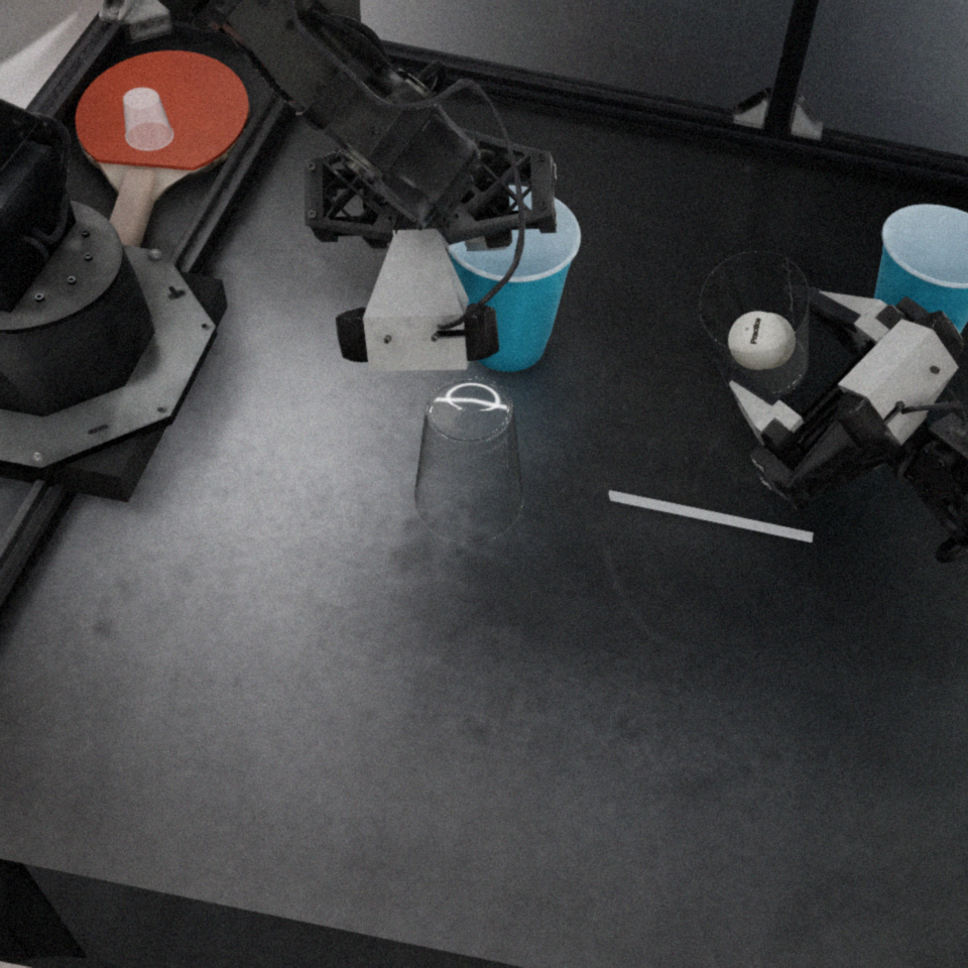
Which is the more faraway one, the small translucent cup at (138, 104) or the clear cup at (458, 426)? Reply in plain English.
The small translucent cup is further.
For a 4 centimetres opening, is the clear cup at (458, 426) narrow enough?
No
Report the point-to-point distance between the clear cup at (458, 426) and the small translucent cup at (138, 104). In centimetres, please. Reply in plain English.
They're about 43 centimetres apart.
